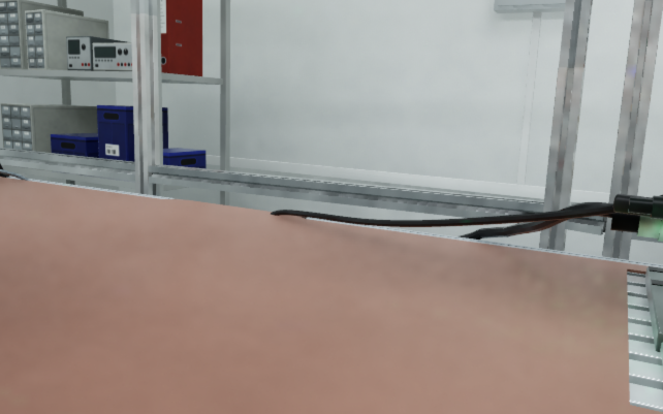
In this image, which is closer: the spot at (499, 294) or the spot at (367, 264)?
spot at (499, 294)
In this image, which is closer: the spot at (595, 279) or the spot at (301, 310)?
spot at (301, 310)
In this image, which is closer: the spot at (553, 391) or the spot at (133, 269)?
spot at (553, 391)
How far into the scene is the spot at (174, 265), counting from the camera? (Unit: millimeters) Number only.
424
what's the real distance the spot at (595, 279) to the spot at (553, 391)
(Unit: millimeters) Number only.
205
What distance separates the spot at (499, 294) from the spot at (301, 310)? (Unit: millimeters) Number only.
138
The spot at (174, 265) from the spot at (133, 269), distance? (Unit: millimeters) Number only.
28
